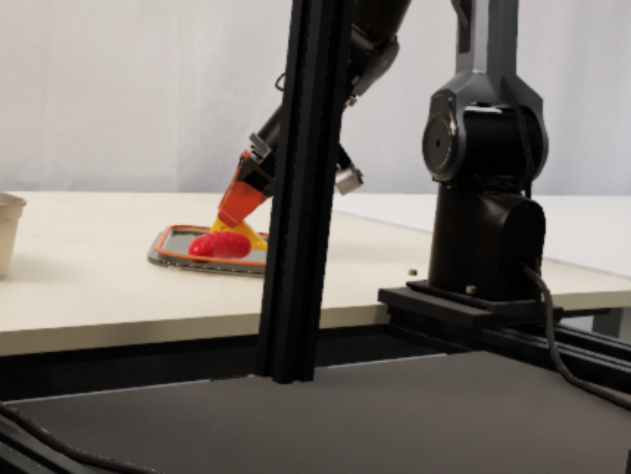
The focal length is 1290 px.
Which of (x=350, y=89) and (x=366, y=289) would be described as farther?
(x=350, y=89)

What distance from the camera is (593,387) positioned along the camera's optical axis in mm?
956

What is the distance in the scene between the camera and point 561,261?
5.037 ft

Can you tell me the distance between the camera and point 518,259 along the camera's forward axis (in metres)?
1.15

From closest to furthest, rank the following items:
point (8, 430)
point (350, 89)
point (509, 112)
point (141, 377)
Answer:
point (8, 430)
point (141, 377)
point (509, 112)
point (350, 89)

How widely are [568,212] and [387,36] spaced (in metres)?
0.89

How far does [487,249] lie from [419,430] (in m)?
0.32

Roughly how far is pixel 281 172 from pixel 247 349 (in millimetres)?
320

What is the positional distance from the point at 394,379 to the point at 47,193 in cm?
87.5

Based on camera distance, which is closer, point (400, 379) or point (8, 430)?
point (8, 430)

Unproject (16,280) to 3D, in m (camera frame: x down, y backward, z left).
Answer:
(0.036, -1.080, 0.251)

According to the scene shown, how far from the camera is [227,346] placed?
1088 mm

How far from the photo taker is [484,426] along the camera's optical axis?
839mm

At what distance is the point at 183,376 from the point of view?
1120mm

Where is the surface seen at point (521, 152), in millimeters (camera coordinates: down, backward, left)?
(-72, -1119, -176)

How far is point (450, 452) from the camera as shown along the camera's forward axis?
771 mm

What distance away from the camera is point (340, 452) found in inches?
29.35
